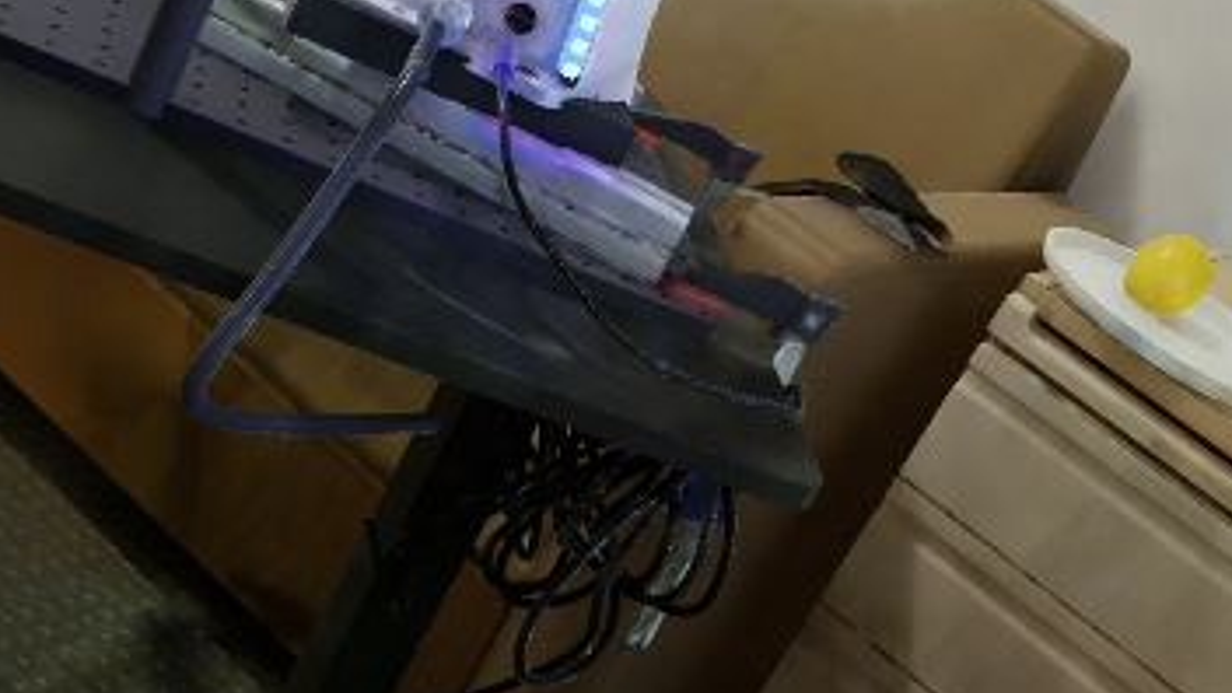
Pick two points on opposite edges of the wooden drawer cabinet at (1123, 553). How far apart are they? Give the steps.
Real size ≈ 13.9 cm
Endpoints: (1080, 611), (1179, 480)
Apparent size = √((1179 − 1080)² + (611 − 480)²) = 164 px
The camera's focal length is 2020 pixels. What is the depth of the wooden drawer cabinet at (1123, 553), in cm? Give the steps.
Distance = focal length × real size / apparent size = 2020 × 13.9 / 164 = 171.2 cm
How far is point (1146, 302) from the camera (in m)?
1.73
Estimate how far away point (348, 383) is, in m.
1.82
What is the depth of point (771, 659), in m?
2.11
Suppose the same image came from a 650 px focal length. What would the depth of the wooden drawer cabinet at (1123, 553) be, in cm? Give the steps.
Distance = focal length × real size / apparent size = 650 × 13.9 / 164 = 55.1 cm
